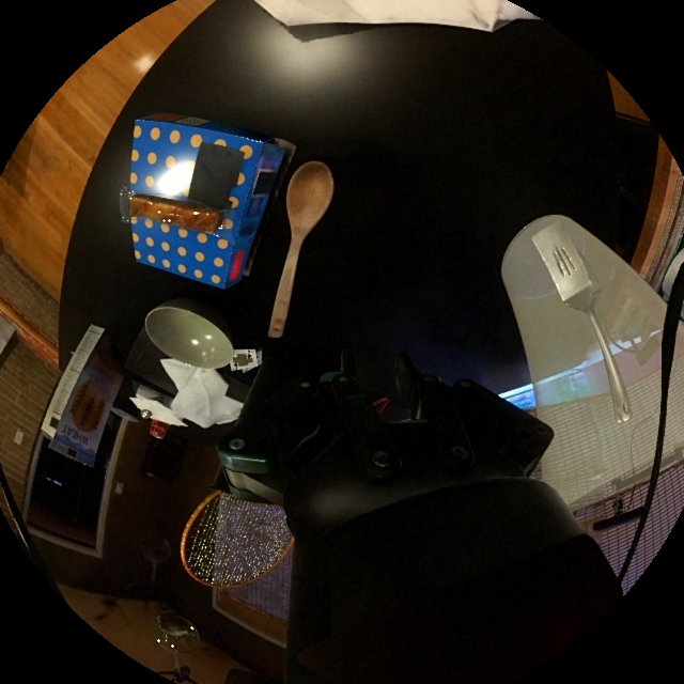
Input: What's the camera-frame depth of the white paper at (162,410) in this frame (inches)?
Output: 26.9 in
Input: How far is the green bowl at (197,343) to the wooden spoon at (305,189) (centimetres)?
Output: 35.3 cm
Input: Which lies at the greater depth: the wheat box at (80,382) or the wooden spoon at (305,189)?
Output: The wheat box
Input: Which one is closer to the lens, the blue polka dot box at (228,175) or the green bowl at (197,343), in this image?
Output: The blue polka dot box
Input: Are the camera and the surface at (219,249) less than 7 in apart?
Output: No
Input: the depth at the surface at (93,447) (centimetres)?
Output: 41.6 cm
